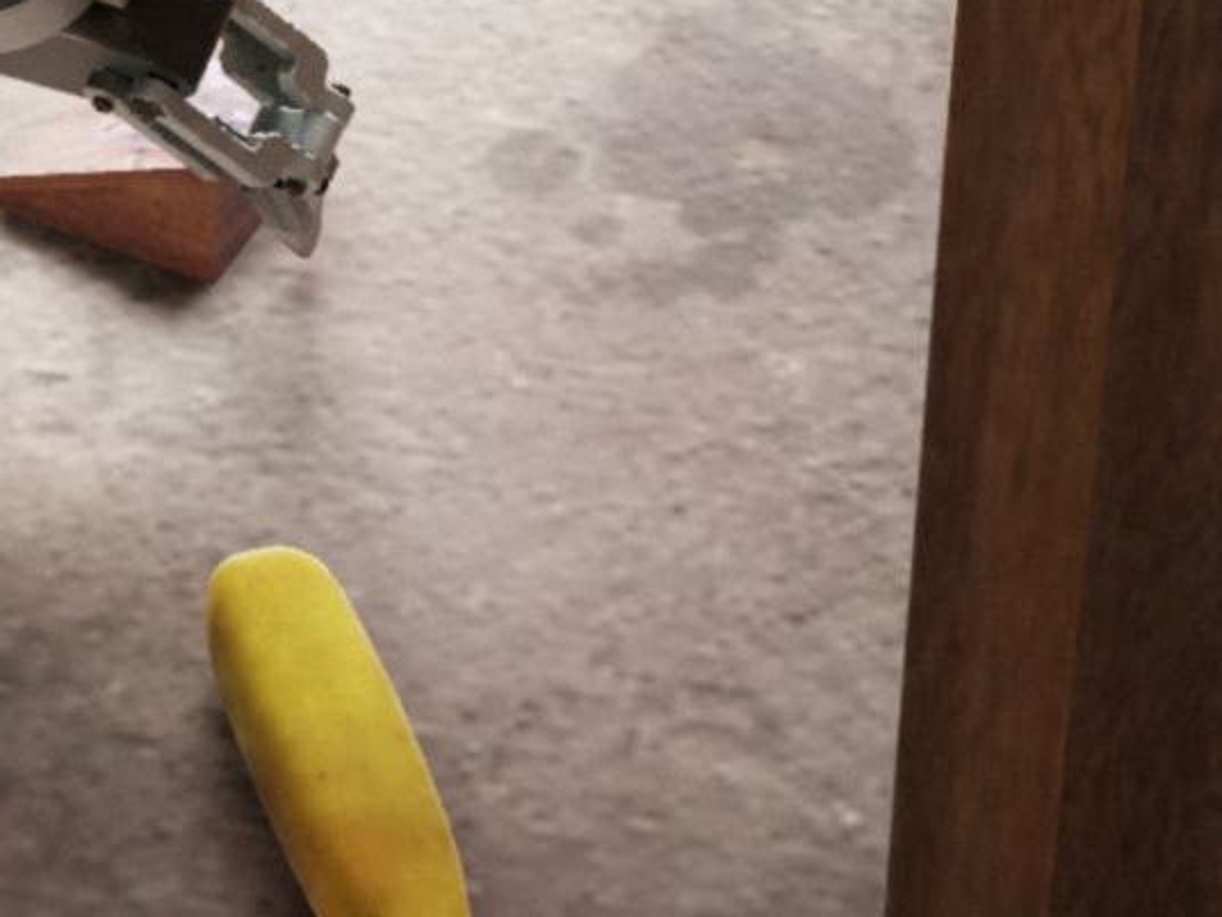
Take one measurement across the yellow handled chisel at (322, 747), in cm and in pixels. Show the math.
Real size ≈ 3.7 cm
Edge pixels: (251, 776), (405, 714)
Size in the image = √((405 - 251)² + (776 - 714)²) = 166 px
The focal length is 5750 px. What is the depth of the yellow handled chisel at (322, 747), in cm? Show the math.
Distance = focal length × real size / size in the image = 5750 × 3.7 / 166 = 128.2 cm
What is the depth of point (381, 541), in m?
1.309
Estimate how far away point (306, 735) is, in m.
1.206
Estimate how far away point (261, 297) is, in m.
1.381
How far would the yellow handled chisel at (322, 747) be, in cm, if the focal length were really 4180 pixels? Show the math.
Distance = focal length × real size / size in the image = 4180 × 3.7 / 166 = 93.2 cm
